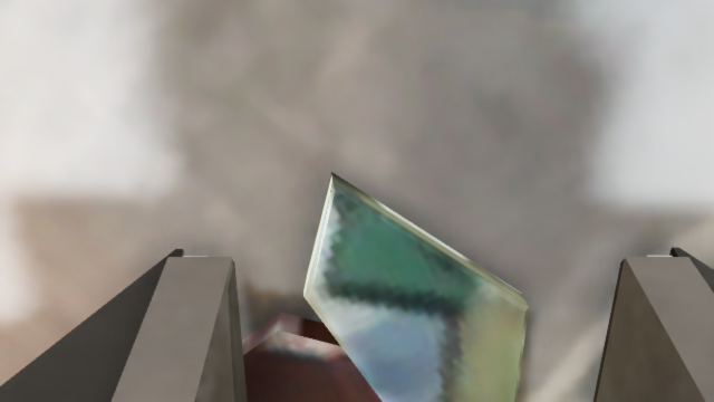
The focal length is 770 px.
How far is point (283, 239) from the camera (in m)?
0.085
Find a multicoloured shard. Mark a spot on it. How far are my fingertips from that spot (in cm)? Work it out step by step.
Where the fingertips would meet: pixel (422, 364), depth ≈ 8.0 cm
Multicoloured shard: pixel (360, 270), depth ≈ 8.0 cm
Ahead = object depth - fingertip depth = 8.0 - 8.0 = 0.0 cm
Right of the fingertips ≈ -0.6 cm
Down from the fingertips ≈ -1.0 cm
Straight-line distance = √(ahead² + right² + down²) = √(0.0² + (-0.6)² + (-1.0)²) = 1.2 cm
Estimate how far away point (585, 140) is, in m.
0.076
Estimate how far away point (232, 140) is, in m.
0.079
